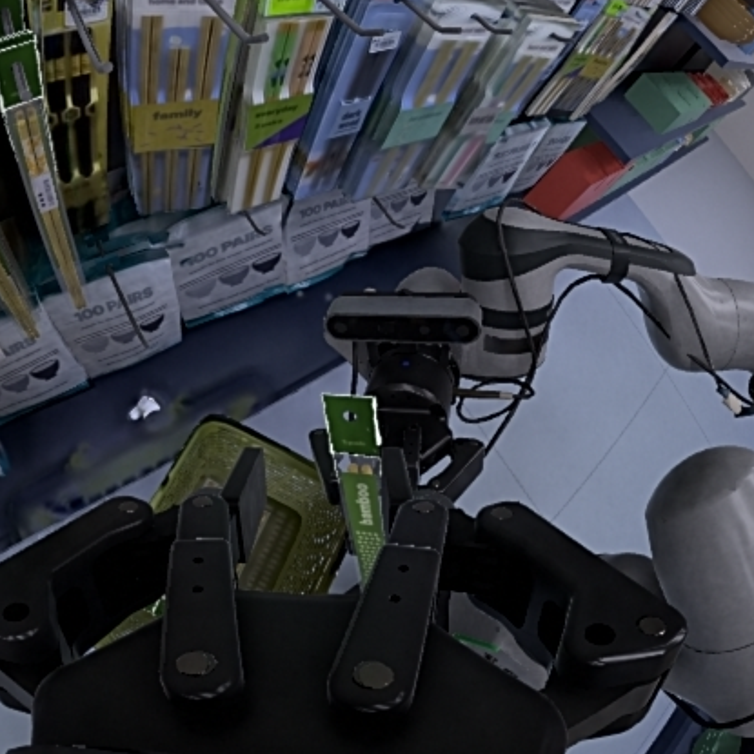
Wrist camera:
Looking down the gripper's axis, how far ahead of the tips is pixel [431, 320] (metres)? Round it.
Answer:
0.21 m
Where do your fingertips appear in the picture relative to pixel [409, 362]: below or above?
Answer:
Below
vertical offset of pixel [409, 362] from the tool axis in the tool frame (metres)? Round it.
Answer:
0.02 m down
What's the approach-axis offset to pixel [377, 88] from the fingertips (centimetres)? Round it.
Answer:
31 cm
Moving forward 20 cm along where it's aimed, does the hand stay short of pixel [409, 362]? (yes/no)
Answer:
Yes
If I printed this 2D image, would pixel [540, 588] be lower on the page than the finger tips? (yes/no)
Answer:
Yes
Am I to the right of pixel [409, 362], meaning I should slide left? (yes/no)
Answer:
No
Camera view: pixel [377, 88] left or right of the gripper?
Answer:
Right
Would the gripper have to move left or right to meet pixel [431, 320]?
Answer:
Right
